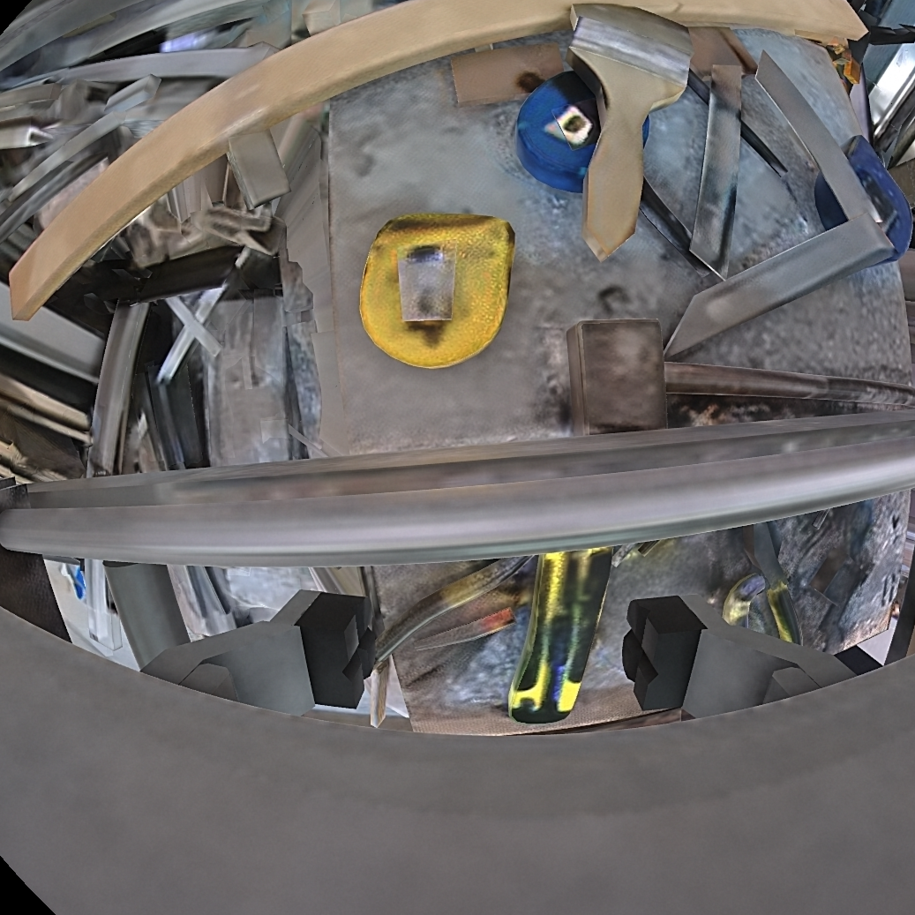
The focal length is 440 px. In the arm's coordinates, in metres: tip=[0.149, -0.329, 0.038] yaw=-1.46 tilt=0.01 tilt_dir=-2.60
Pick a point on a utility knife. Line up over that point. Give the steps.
Utility knife: pixel (550, 686)
Spot straight below the gripper: (496, 531)
Offset right in the picture ≈ 0.034 m
Offset up in the picture ≈ -0.120 m
Picture right, in the arm's axes = (cos(yaw), sin(yaw)) = (cos(-1.46), sin(-1.46)) = (0.111, -0.994)
Picture up, in the arm's axes = (-sin(yaw), cos(yaw)) = (0.994, 0.111)
Move = offset right · picture right + offset up · picture up = 0.034 · (0.111, -0.994) + (-0.120) · (0.994, 0.111) = (-0.116, -0.047) m
Target = tip + move = (0.149, -0.329) + (-0.116, -0.047) = (0.033, -0.376) m
Length of the move = √((-0.116)² + (-0.047)²) = 0.125 m
Lined up to begin with (within 0.02 m)? 0.125 ≥ 0.02, so no
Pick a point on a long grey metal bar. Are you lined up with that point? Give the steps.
Long grey metal bar: pixel (324, 492)
Spot straight below the gripper: (496, 531)
Offset right in the picture ≈ -0.060 m
Offset up in the picture ≈ 0.013 m
Picture right, in the arm's axes = (cos(yaw), sin(yaw)) = (cos(-1.46), sin(-1.46)) = (0.111, -0.994)
Picture up, in the arm's axes = (-sin(yaw), cos(yaw)) = (0.994, 0.111)
Move = offset right · picture right + offset up · picture up = -0.060 · (0.111, -0.994) + 0.013 · (0.994, 0.111) = (0.006, 0.061) m
Target = tip + move = (0.149, -0.329) + (0.006, 0.061) = (0.155, -0.268) m
Length of the move = √(0.006² + 0.061²) = 0.061 m
Lined up (within 0.02 m)? 0.061 ≥ 0.02, so no
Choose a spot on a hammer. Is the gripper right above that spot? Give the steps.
Hammer: pixel (627, 397)
Spot straight below the gripper: (496, 531)
Offset right in the picture ≈ 0.059 m
Offset up in the picture ≈ 0.046 m
Picture right, in the arm's axes = (cos(yaw), sin(yaw)) = (cos(-1.46), sin(-1.46)) = (0.111, -0.994)
Picture up, in the arm's axes = (-sin(yaw), cos(yaw)) = (0.994, 0.111)
Move = offset right · picture right + offset up · picture up = 0.059 · (0.111, -0.994) + 0.046 · (0.994, 0.111) = (0.052, -0.054) m
Target = tip + move = (0.149, -0.329) + (0.052, -0.054) = (0.201, -0.383) m
Length of the move = √(0.052² + (-0.054)²) = 0.075 m
Lined up (within 0.02 m)? 0.075 ≥ 0.02, so no
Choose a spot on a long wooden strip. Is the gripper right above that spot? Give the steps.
Long wooden strip: pixel (69, 236)
Spot straight below the gripper: (496, 531)
Offset right in the picture ≈ -0.298 m
Offset up in the picture ≈ 0.166 m
Picture right, in the arm's axes = (cos(yaw), sin(yaw)) = (cos(-1.46), sin(-1.46)) = (0.111, -0.994)
Picture up, in the arm's axes = (-sin(yaw), cos(yaw)) = (0.994, 0.111)
Move = offset right · picture right + offset up · picture up = -0.298 · (0.111, -0.994) + 0.166 · (0.994, 0.111) = (0.132, 0.315) m
Target = tip + move = (0.149, -0.329) + (0.132, 0.315) = (0.281, -0.014) m
Length of the move = √(0.132² + 0.315²) = 0.342 m
Lined up (within 0.02 m)? 0.342 ≥ 0.02, so no
